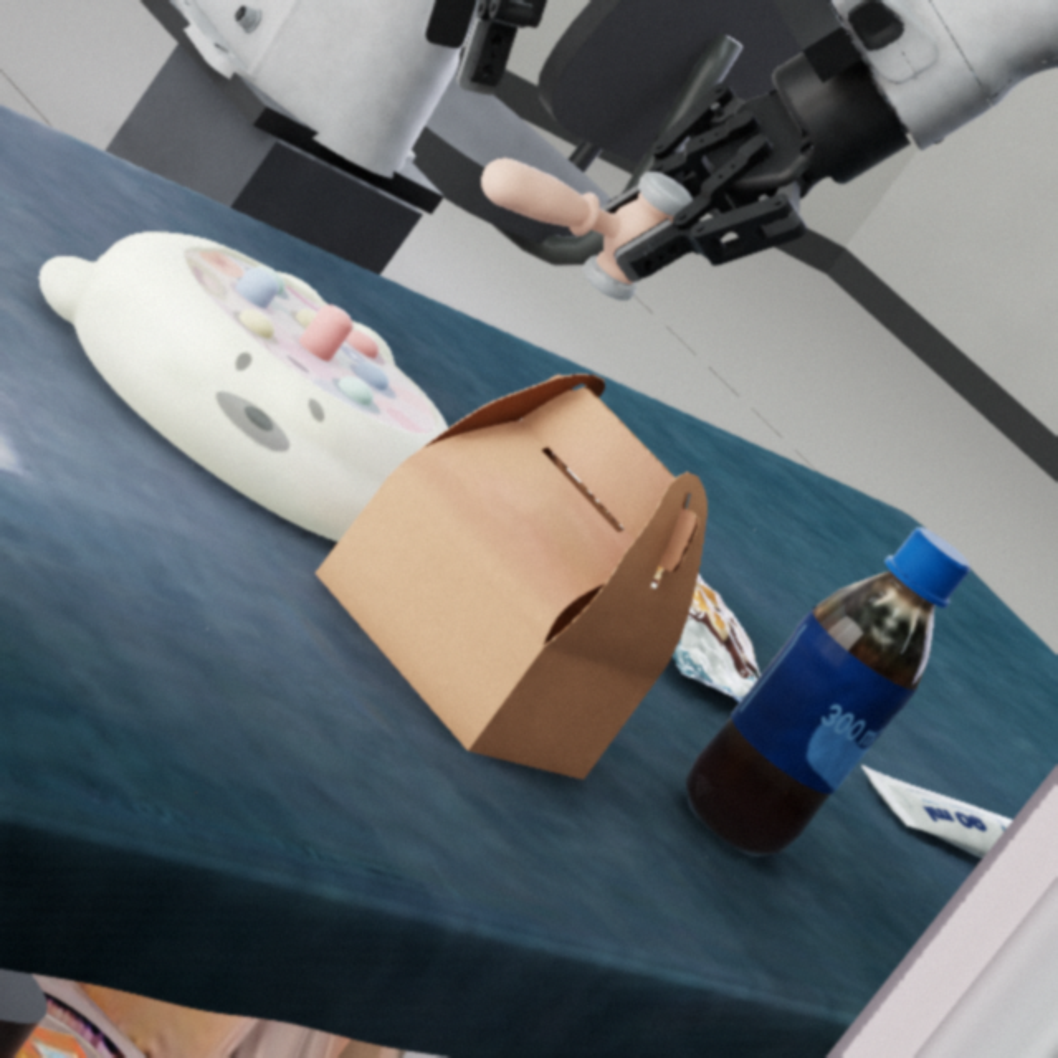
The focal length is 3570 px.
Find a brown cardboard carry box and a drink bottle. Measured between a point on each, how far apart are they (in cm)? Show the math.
Brown cardboard carry box: pixel (503, 655), depth ≈ 146.4 cm
Drink bottle: pixel (748, 782), depth ≈ 156.9 cm
Gap across the image ≈ 12.2 cm
Depth gap = 156.9 − 146.4 = 10.5 cm
Total distance = √(gap across the image² + depth gap²) = √(12.2² + 10.5²) = 16.1 cm
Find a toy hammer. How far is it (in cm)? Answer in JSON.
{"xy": [511, 192], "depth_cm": 194.8}
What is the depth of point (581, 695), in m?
1.489
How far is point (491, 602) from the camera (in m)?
1.474
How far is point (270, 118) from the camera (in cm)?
227.4
